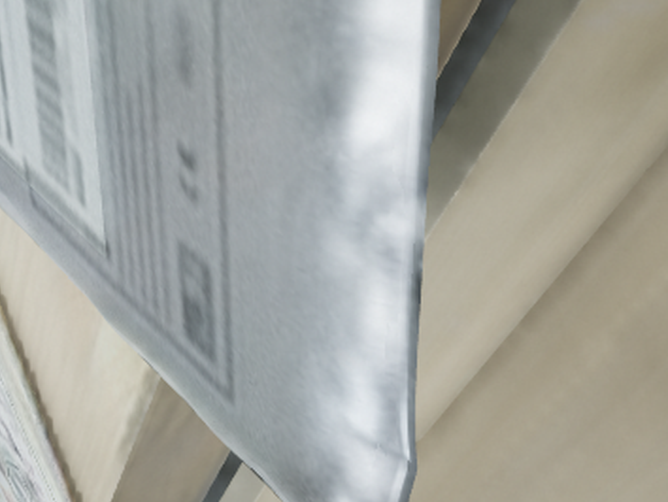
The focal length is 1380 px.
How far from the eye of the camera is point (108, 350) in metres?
0.324

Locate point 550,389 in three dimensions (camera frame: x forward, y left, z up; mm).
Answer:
(437, -68, -44)

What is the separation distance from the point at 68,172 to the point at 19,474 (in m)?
0.175

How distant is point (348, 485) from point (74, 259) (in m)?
0.091

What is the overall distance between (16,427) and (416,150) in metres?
0.249

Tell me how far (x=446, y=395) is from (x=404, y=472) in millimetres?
259

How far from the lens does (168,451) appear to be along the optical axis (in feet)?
1.151

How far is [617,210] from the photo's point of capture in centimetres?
38.4

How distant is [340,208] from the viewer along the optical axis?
194 mm

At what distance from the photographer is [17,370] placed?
38.2 cm

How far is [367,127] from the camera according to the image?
0.185m

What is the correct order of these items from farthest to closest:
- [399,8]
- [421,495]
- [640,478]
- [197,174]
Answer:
1. [421,495]
2. [640,478]
3. [197,174]
4. [399,8]

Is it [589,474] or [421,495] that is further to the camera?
[421,495]

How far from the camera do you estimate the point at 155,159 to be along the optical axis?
9.14 inches

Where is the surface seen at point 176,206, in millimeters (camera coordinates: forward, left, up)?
(231, 26, 7)

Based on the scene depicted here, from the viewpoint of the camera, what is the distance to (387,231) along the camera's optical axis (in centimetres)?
19.3

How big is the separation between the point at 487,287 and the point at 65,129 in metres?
0.158

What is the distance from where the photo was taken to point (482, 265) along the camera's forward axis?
14.27 inches

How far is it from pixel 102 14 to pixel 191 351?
6.1cm

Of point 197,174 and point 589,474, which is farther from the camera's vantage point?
point 589,474

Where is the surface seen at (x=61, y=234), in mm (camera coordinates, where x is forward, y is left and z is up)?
(284, 56, 3)

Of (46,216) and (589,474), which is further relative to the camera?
(589,474)

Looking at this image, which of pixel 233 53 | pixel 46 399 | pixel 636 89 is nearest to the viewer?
pixel 233 53
